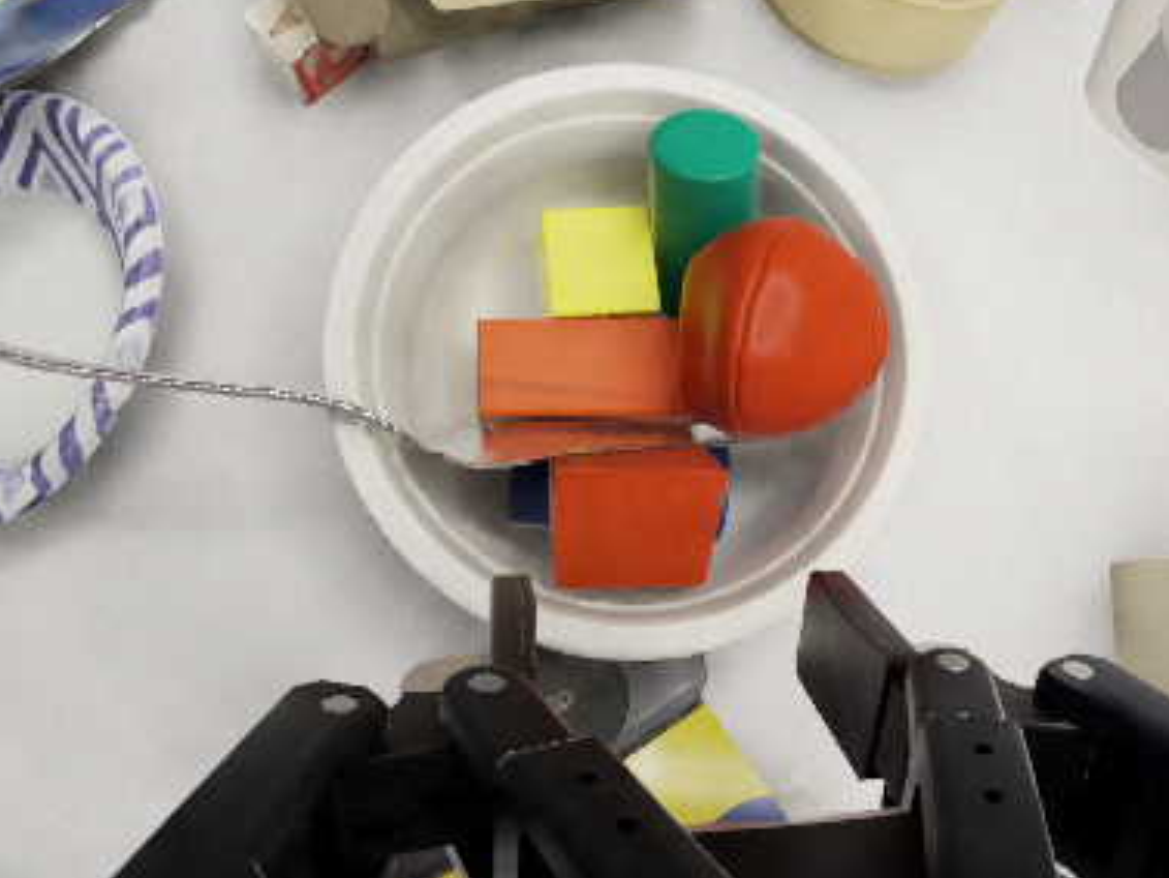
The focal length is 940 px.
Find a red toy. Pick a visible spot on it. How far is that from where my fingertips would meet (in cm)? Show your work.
Where the fingertips would meet: at (665, 615), depth ≈ 16.5 cm
Red toy: at (776, 321), depth ≈ 20.8 cm
Ahead = object depth - fingertip depth = 20.8 - 16.5 = 4.3 cm
Right of the fingertips ≈ 3.4 cm
Down from the fingertips ≈ -5.7 cm
Distance = sqrt(ahead^2 + right^2 + down^2) = sqrt(4.3^2 + 3.4^2 + (-5.7)^2) = 7.9 cm
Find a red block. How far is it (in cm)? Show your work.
Pixel: (634, 522)
Opposite edges: (548, 521), (719, 515)
Apparent size = sqrt((719 - 548)^2 + (521 - 515)^2) = 171 px
Actual size ≈ 4.0 cm
Depth = focal length * actual size / apparent size = 940 * 4.0 / 171 = 22.0 cm
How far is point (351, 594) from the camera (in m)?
0.278
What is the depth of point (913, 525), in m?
0.273
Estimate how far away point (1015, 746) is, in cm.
8.7
